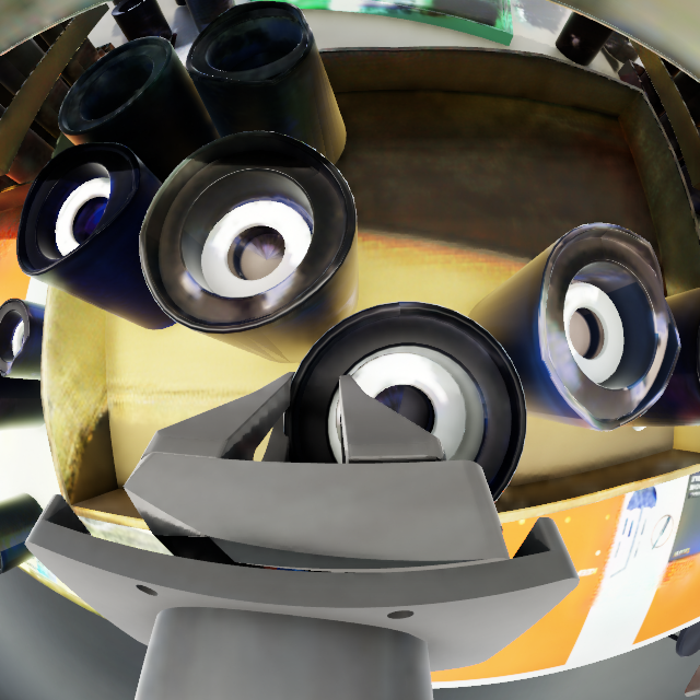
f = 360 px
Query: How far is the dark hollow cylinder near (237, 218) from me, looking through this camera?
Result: 16.6 cm
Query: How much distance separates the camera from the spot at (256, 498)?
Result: 5.9 cm
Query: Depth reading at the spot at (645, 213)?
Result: 25.2 cm
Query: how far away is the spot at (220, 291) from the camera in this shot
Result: 16.0 cm
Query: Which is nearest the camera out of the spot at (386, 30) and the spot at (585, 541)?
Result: the spot at (585, 541)
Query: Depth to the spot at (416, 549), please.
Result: 4.8 cm
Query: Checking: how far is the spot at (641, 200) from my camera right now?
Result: 25.4 cm
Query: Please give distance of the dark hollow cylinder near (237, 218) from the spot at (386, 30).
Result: 57.0 cm
